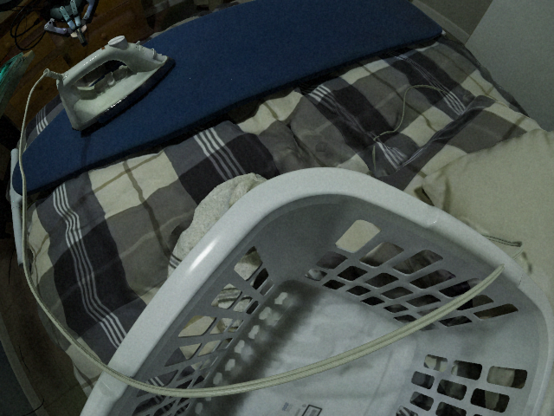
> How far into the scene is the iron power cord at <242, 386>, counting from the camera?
Approximately 10.8 cm.
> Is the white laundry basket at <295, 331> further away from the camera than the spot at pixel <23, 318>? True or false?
False.
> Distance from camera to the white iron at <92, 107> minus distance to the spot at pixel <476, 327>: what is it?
Approximately 14.1 cm.
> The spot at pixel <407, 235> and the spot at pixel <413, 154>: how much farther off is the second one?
Approximately 25.1 cm.
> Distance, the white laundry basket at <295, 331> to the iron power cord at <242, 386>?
Approximately 27.5 cm.
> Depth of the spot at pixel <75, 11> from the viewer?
Approximately 27.5 cm.
